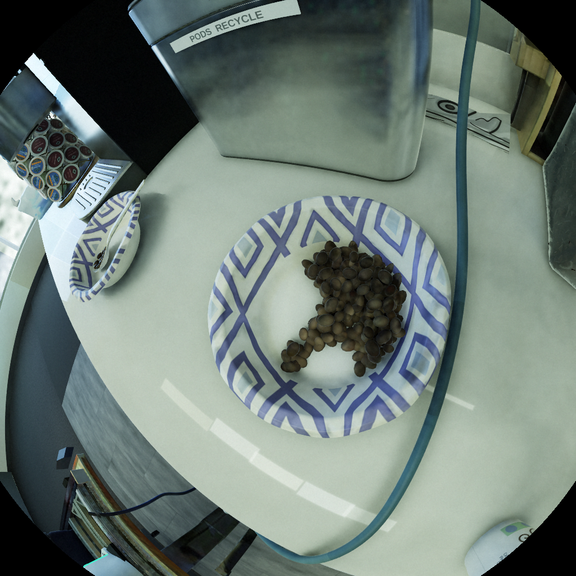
Is point (217,140) less than 13 centimetres out from the lens? -> nope
Can you tell how far the blue cable @ (461,161) is from the camera? Round it. Don't use digits. -> eleven centimetres
Looking at this photo, would you say the drip tray @ (95,191) is nearer to the camera than point (293,234)? -> nope
Does the gap between the lens and point (322,180) exceed 50 centimetres? -> nope
What depth does the camera see point (217,171) at? Round it. Don't use digits. -> twenty-five centimetres
By what amount is point (66,177) deeper than point (385,340)? Round it. Don't use digits. -> twenty-three centimetres
Point (344,57) is how far from the camera? Round it. Don't use digits. -> nine centimetres
